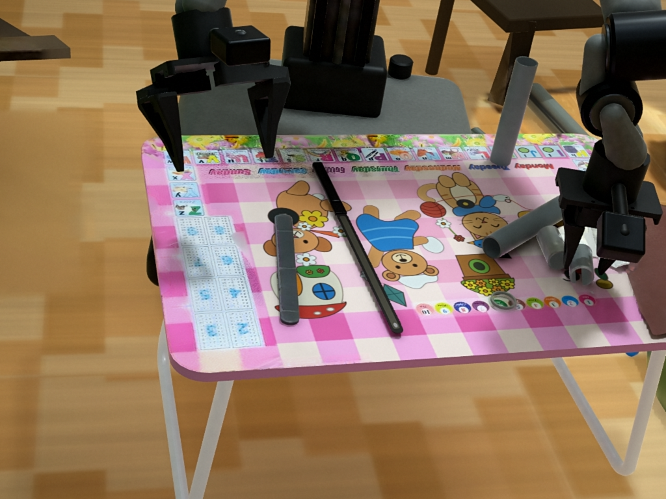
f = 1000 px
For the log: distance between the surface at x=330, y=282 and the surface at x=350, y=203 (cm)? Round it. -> 15 cm.
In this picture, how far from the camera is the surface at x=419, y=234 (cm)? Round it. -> 112 cm.
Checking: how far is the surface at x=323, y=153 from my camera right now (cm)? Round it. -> 123 cm.
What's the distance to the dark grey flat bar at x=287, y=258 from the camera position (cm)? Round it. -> 105 cm.
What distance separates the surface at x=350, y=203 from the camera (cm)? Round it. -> 115 cm.
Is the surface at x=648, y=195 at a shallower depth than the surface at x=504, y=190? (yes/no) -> Yes.
